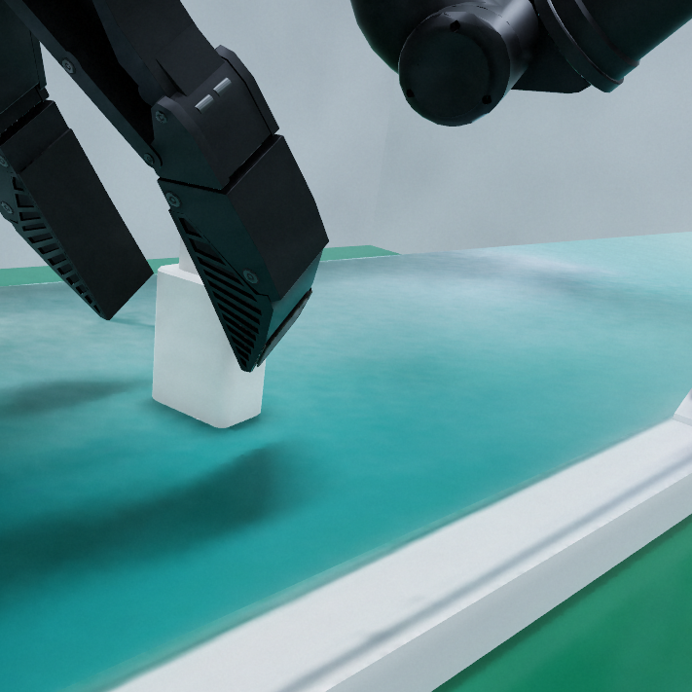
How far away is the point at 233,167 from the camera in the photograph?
0.599 ft

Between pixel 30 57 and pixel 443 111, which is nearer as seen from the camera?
pixel 30 57

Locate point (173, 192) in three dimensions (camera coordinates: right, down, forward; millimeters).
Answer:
(-44, -39, 193)

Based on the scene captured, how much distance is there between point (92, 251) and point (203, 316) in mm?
46

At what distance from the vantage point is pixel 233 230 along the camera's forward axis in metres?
0.19

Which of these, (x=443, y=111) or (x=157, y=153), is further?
(x=443, y=111)

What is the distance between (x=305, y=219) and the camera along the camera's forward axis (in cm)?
20.3

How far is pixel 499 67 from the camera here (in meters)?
0.52

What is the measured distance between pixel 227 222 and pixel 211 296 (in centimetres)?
3.7

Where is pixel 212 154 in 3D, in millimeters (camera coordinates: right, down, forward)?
(-31, -44, 177)

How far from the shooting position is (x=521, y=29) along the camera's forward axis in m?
0.55

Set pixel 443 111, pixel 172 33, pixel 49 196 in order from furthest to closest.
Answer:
pixel 443 111, pixel 49 196, pixel 172 33

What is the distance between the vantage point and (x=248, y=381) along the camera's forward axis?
0.28m

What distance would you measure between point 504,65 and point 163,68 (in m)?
0.40

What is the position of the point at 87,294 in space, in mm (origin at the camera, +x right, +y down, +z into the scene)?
(-94, -19, 271)

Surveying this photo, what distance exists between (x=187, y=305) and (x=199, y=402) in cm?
3.6

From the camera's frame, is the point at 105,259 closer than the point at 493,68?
Yes

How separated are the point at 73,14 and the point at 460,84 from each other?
1.285ft

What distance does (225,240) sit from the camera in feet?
0.64

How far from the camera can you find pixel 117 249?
27.3 cm

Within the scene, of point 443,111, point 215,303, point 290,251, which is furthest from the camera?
point 443,111

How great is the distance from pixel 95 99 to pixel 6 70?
55 mm

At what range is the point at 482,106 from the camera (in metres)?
0.54
